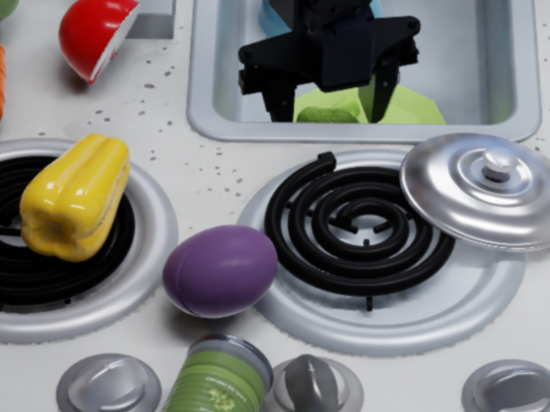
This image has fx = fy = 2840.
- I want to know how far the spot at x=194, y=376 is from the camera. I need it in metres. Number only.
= 1.35
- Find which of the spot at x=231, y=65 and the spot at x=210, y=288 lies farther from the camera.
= spot at x=231, y=65
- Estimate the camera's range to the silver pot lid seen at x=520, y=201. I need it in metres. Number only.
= 1.47
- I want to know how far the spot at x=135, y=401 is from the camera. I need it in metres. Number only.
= 1.39
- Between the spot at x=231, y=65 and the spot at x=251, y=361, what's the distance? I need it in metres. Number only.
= 0.33
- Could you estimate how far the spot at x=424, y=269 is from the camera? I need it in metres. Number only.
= 1.44
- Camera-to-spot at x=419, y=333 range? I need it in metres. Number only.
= 1.42
